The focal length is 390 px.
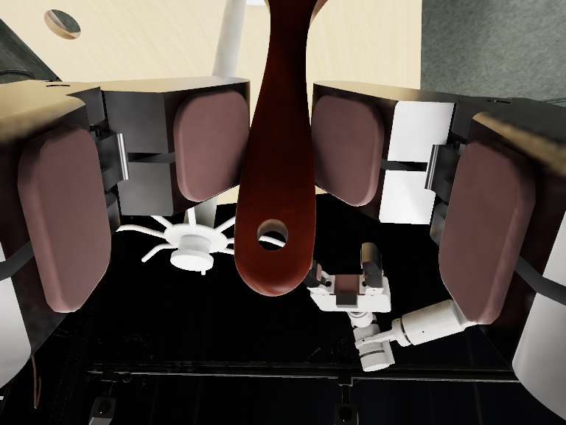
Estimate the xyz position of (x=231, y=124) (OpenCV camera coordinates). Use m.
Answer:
(-0.015, -0.026, 0.118)

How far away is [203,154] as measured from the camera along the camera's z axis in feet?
0.36

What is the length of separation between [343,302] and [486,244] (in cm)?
72.1

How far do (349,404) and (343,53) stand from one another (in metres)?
0.99

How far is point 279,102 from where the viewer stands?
134 mm

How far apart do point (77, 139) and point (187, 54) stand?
62.1 centimetres

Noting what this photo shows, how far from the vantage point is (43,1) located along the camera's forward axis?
56.0cm

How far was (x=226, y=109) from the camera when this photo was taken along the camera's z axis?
11.4 cm

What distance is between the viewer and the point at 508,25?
4.031ft

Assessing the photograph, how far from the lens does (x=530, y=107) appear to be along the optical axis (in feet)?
0.28

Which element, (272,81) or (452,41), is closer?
(272,81)

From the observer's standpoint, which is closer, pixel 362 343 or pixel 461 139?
pixel 461 139

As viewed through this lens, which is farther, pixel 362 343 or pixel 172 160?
pixel 362 343

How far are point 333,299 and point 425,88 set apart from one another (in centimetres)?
100.9

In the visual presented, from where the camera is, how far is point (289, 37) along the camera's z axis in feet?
0.47

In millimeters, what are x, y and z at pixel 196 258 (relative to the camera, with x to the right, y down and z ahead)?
(-50, 27, 230)

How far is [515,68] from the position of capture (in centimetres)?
137.1
